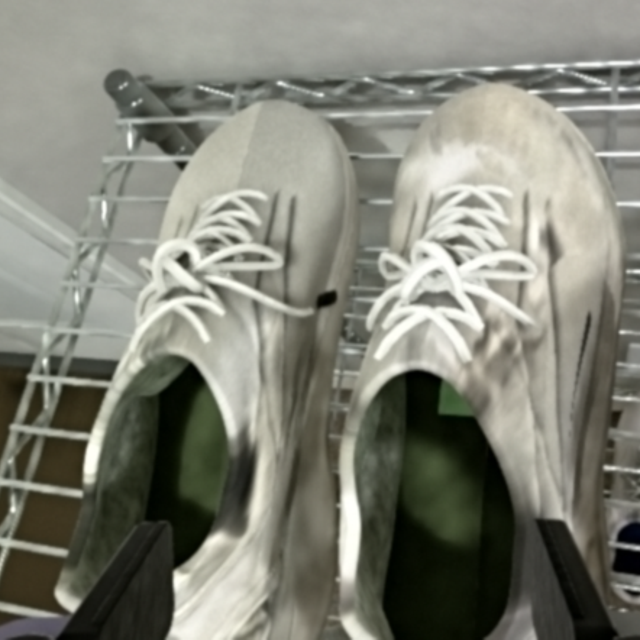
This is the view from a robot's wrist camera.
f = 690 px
fingertip-to-wire rack near (x=146, y=113) distance:
411 mm.
left or right from the jaws to the surface at (x=93, y=565):
Left.
